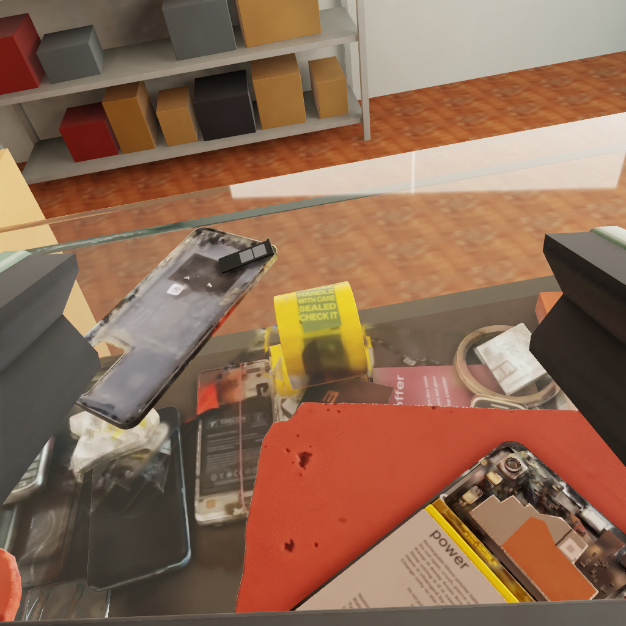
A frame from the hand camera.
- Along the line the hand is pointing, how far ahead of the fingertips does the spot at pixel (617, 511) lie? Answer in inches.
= 3.0
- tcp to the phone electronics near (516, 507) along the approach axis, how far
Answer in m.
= 0.078
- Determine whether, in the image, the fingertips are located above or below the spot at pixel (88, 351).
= above
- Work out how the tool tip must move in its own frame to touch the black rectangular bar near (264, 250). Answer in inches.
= left: 1.2; down: 2.9; forward: 10.4
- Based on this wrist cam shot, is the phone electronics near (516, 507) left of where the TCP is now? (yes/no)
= no
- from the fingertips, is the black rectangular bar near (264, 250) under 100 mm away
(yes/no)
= no
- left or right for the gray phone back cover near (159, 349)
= left
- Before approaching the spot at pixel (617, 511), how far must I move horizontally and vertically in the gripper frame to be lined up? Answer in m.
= right: 0.133; down: 0.136
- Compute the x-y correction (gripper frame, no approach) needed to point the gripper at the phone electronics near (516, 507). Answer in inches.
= right: 3.5; down: 5.3
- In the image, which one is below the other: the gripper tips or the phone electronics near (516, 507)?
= the phone electronics near (516, 507)
